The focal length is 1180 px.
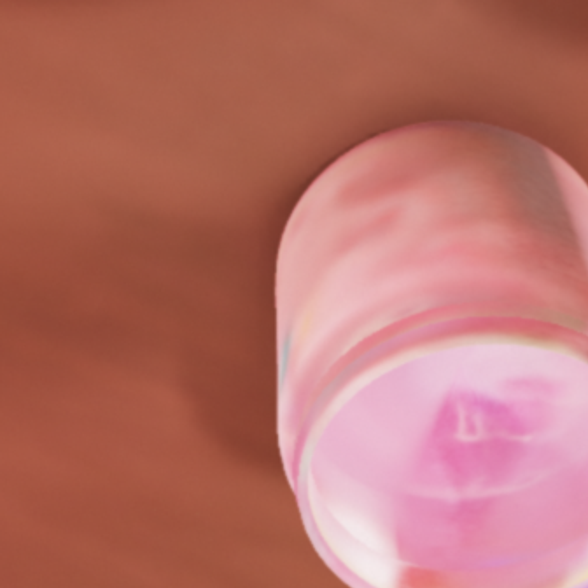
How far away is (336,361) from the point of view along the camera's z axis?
0.243 m

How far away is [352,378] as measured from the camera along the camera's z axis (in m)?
0.234

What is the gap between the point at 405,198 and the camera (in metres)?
0.271

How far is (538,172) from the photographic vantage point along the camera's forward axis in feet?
0.931

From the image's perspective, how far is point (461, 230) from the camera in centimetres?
25.3

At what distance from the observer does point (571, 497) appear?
291mm

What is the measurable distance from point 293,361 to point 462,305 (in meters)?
0.043

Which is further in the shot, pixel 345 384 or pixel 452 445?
pixel 452 445

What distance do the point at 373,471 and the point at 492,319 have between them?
0.087m

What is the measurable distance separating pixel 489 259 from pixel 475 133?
6.3cm

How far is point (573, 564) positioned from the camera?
267mm

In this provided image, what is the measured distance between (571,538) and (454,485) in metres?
0.036

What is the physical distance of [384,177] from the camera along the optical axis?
0.284 meters

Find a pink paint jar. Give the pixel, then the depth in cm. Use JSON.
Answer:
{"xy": [524, 440], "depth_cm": 29.9}

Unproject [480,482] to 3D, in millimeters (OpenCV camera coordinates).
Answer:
(49, 49, 305)

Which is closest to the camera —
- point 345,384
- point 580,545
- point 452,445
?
point 345,384

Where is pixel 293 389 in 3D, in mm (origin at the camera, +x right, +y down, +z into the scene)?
(0, 21, 255)

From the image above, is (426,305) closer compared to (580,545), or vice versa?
(426,305)
